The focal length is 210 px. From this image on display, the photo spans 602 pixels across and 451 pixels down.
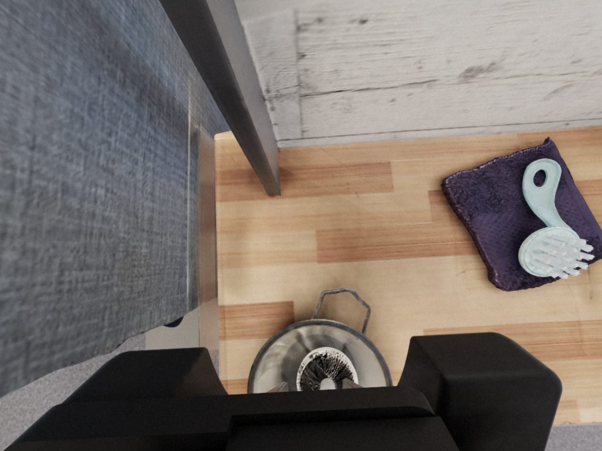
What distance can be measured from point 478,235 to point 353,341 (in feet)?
0.451

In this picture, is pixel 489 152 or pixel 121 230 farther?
pixel 489 152

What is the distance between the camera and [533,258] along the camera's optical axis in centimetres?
16.0

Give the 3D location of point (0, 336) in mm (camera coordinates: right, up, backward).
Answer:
(-101, -38, -74)

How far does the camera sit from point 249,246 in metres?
0.193

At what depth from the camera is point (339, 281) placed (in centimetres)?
18.5

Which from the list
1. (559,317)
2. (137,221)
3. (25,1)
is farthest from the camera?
(559,317)

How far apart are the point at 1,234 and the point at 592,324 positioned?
0.370 meters

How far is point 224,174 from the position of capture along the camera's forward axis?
20.4 centimetres

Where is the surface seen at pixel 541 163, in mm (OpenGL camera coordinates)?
(202, 52, -174)

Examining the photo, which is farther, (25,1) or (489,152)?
(489,152)

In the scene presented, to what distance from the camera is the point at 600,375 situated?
0.163 meters

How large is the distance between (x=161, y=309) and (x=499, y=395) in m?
0.177

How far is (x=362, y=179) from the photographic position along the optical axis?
19.7cm

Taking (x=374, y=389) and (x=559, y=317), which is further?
(x=559, y=317)

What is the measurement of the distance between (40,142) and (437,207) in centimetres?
25.0

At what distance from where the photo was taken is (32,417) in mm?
751

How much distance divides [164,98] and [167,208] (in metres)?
0.087

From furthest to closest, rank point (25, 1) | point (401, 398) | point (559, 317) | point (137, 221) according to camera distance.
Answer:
point (559, 317) > point (137, 221) > point (25, 1) > point (401, 398)

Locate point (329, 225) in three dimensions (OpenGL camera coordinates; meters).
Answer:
(0.026, -0.001, -0.192)

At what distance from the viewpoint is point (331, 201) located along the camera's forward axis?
19.5 cm

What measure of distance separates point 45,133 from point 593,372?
38.8cm

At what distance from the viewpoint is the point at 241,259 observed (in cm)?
19.2
